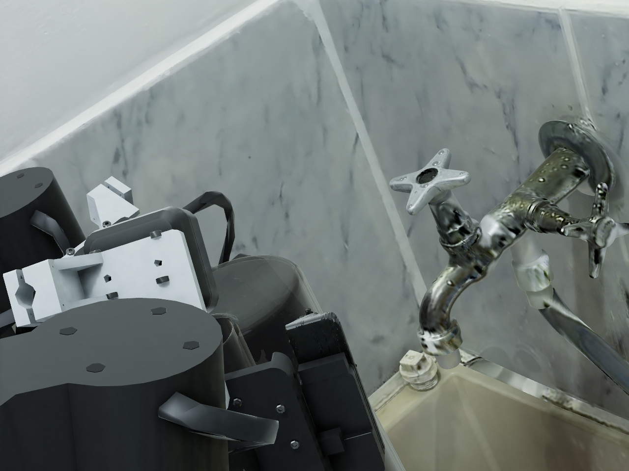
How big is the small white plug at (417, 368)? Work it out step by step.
Real size ≈ 3.5 cm
Edge pixels: (404, 356), (434, 384)
Apparent size = √((434 − 404)² + (384 − 356)²) = 41 px
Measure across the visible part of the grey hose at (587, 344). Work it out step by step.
Real size ≈ 1.6 cm
Edge pixels: (580, 352), (598, 334)
Apparent size = √((598 − 580)² + (352 − 334)²) = 25 px
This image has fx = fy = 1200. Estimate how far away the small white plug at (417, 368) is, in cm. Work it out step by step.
Depth = focal length × real size / apparent size = 1200 × 3.5 / 41 = 102.4 cm
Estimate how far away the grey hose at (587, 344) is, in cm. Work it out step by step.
Depth = focal length × real size / apparent size = 1200 × 1.6 / 25 = 76.8 cm
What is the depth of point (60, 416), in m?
0.32
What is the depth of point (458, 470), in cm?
104.5
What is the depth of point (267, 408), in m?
0.45
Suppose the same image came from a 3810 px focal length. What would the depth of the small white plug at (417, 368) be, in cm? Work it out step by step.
Depth = focal length × real size / apparent size = 3810 × 3.5 / 41 = 325.2 cm
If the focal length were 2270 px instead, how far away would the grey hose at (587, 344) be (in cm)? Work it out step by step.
Depth = focal length × real size / apparent size = 2270 × 1.6 / 25 = 145.3 cm
